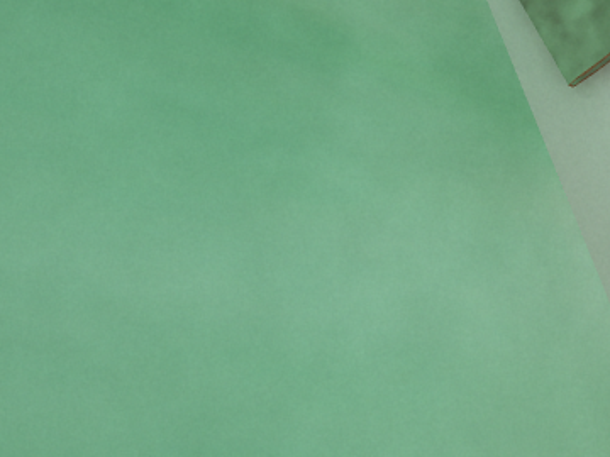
The distance between the lens and the surface at <593, 41> is 33.7 cm.
The distance between the lens and the surface at <593, 21> is 33.7 cm.
From where the picture was taken, the surface at <585, 34> is about 34.0 cm away.
From where the picture was taken, the surface at <602, 24> is about 33.4 cm away.
